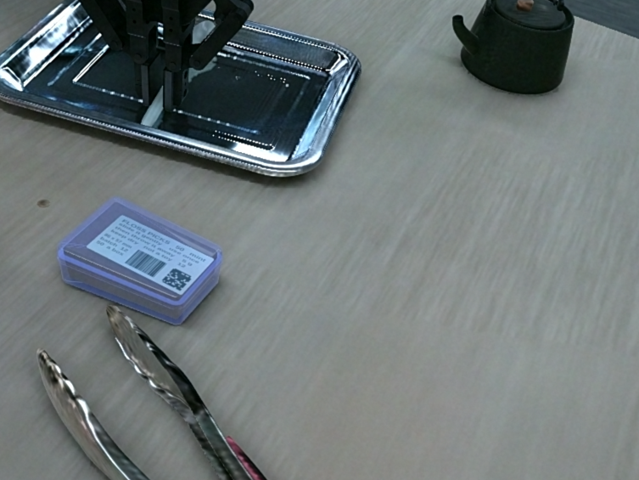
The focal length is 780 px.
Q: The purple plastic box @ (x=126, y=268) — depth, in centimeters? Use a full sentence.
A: From where the picture was taken, the purple plastic box @ (x=126, y=268) is about 43.8 cm away.
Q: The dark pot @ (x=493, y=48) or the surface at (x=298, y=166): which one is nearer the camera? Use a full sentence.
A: Measured from the camera, the closer of the dark pot @ (x=493, y=48) and the surface at (x=298, y=166) is the surface at (x=298, y=166).
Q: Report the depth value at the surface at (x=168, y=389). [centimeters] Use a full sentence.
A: The surface at (x=168, y=389) appears at a camera distance of 41.7 cm.
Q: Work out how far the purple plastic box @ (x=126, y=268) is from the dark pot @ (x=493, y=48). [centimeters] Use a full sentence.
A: The straight-line distance between the purple plastic box @ (x=126, y=268) and the dark pot @ (x=493, y=48) is 39.6 cm.
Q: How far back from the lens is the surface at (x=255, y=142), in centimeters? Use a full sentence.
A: In camera coordinates, the surface at (x=255, y=142) has a depth of 58.5 cm.
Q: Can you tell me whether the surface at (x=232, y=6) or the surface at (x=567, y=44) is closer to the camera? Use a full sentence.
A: Between the surface at (x=232, y=6) and the surface at (x=567, y=44), the one closer to the camera is the surface at (x=232, y=6).
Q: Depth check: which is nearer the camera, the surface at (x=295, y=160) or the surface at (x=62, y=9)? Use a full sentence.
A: Depth-wise, of the surface at (x=295, y=160) and the surface at (x=62, y=9), the nearer is the surface at (x=295, y=160).
